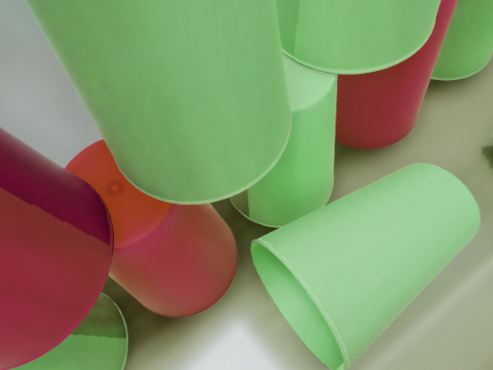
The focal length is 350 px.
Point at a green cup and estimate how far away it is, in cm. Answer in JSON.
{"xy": [366, 269], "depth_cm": 12.1}
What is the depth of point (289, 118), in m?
0.109
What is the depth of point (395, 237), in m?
0.128
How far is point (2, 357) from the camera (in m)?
0.084
